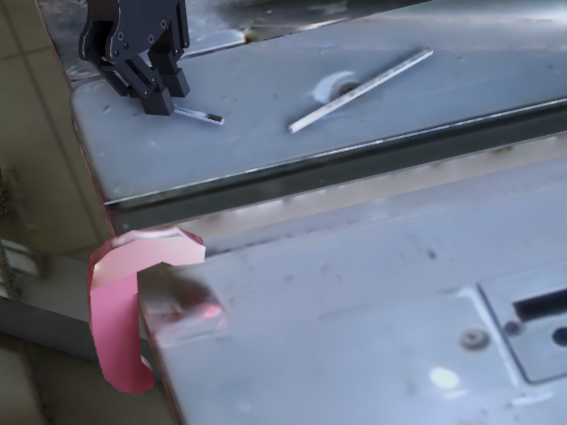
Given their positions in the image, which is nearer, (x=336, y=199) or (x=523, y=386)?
(x=523, y=386)

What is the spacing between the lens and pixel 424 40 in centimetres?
162.1

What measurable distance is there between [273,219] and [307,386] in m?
0.13

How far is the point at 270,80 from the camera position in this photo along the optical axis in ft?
5.26

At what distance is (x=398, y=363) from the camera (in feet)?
4.67

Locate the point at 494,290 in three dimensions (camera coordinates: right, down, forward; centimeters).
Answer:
(11.7, 4.3, 145.9)

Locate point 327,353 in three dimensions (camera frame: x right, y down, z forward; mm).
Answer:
(24, 77, 1431)

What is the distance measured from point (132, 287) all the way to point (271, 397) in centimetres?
11.4

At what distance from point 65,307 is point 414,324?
1251mm

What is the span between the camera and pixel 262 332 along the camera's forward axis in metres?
1.45

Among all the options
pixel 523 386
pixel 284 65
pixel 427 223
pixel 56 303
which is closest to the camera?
pixel 523 386

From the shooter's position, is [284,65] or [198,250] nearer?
[198,250]

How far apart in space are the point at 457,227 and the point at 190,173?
0.16 metres

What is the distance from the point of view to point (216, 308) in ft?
4.79

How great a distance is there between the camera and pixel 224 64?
1.62 meters

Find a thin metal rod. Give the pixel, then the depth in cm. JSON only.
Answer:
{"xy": [205, 118], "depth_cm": 157.3}

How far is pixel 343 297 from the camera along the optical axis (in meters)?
1.46

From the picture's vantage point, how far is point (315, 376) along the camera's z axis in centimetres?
141.9
